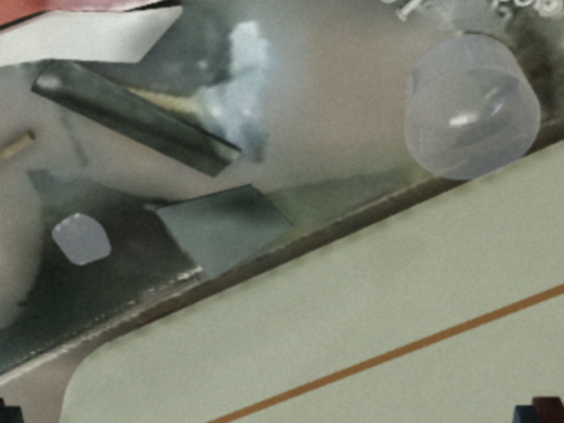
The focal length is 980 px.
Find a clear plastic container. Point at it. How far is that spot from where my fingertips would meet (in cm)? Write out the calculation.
Where the fingertips would meet: at (269, 402), depth ~ 17.2 cm
Clear plastic container: at (444, 126), depth ~ 54.0 cm
Forward = object depth - fingertip depth = 54.0 - 17.2 = 36.8 cm
Right of the fingertips ~ 9.0 cm
Down from the fingertips ~ -11.6 cm
Total distance = sqrt(forward**2 + right**2 + down**2) = sqrt(36.8**2 + 9.0**2 + (-11.6)**2) = 39.6 cm
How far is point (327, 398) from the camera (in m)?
0.500
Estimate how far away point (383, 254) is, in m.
0.546
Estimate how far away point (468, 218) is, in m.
0.527
